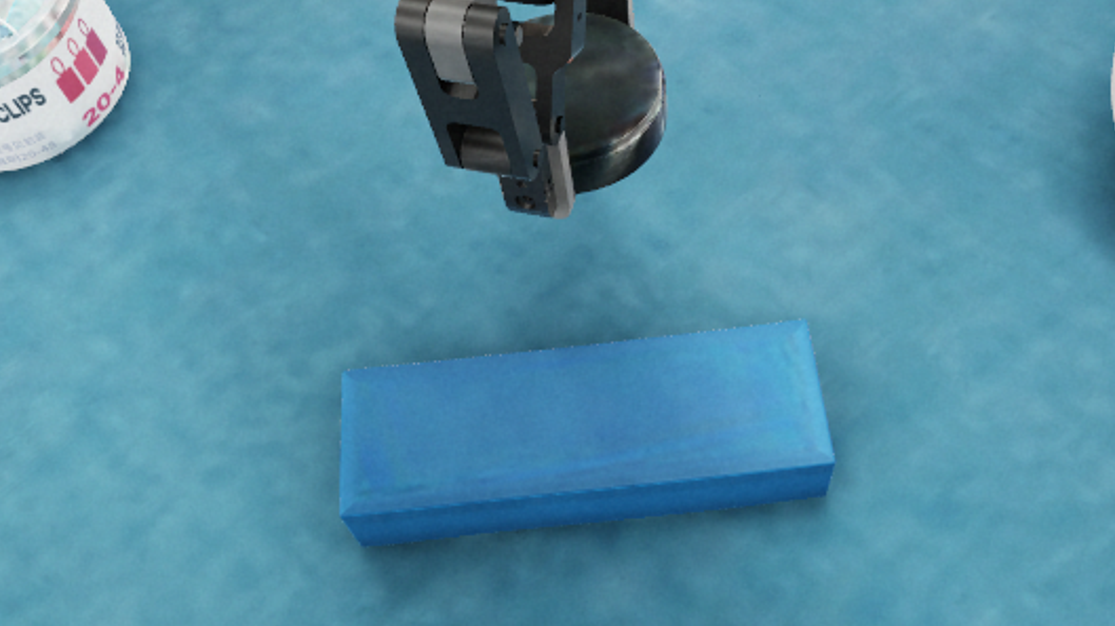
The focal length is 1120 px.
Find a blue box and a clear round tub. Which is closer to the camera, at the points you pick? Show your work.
Blue box: pixel (662, 399), depth ≈ 36.9 cm
Clear round tub: pixel (83, 72), depth ≈ 46.7 cm
Compare the depths: 36.9 < 46.7
Closer to the camera: blue box
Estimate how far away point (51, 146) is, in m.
0.47
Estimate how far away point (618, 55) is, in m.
0.36
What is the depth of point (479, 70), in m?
0.26
